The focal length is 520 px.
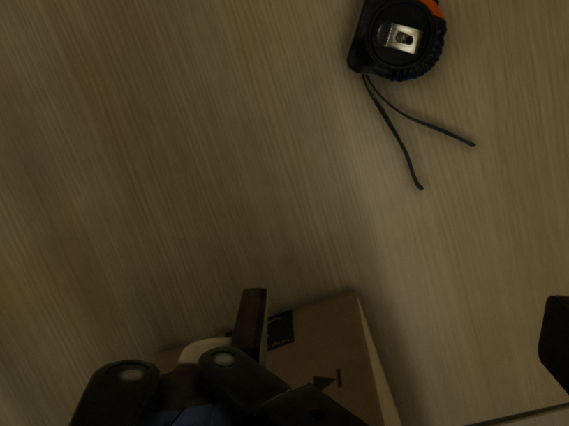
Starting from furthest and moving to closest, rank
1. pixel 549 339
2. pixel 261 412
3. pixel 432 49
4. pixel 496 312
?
pixel 496 312, pixel 432 49, pixel 549 339, pixel 261 412

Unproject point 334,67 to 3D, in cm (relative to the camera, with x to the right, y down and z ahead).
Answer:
(4.2, -12.1, 43.7)

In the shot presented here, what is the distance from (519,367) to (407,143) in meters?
0.254

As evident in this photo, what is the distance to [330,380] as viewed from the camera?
369 mm

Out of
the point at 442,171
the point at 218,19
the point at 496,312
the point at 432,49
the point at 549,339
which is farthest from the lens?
the point at 496,312

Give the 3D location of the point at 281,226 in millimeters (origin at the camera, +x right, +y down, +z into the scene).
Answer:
(-3, 13, 480)

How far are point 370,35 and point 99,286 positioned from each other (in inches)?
13.26

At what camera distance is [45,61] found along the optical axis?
443mm

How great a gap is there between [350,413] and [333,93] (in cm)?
38.0

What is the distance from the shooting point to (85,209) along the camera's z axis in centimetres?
48.1

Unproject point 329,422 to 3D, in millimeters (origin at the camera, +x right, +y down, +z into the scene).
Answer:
(7, 35, 86)

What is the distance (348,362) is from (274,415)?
307mm

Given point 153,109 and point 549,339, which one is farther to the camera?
point 153,109

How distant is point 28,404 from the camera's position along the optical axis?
548 millimetres

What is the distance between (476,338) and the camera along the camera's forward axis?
0.506 metres

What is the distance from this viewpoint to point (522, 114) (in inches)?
17.41

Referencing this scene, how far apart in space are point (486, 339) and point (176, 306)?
30.2 centimetres

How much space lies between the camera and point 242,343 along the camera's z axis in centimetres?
12.3

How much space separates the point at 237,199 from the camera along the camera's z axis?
473 mm

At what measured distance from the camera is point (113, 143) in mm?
462

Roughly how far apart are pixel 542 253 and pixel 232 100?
313 mm

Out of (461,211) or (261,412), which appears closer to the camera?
(261,412)

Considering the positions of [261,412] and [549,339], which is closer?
[261,412]
